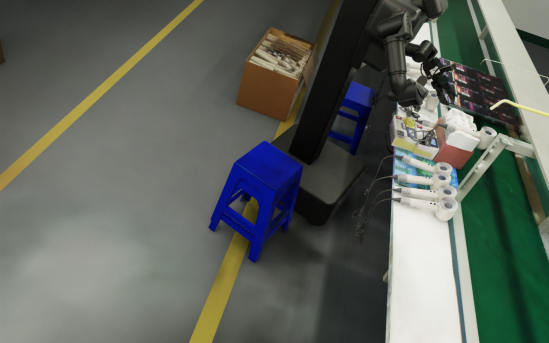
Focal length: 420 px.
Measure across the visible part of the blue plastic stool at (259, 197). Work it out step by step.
Physical span ≈ 54.7 cm
Endpoints: (237, 231), (287, 155)
Span in pixels = √((287 - 237)² + (231 - 155)²) = 91 px
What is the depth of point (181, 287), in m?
2.313
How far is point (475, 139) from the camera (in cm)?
215.4
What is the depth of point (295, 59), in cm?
363.3
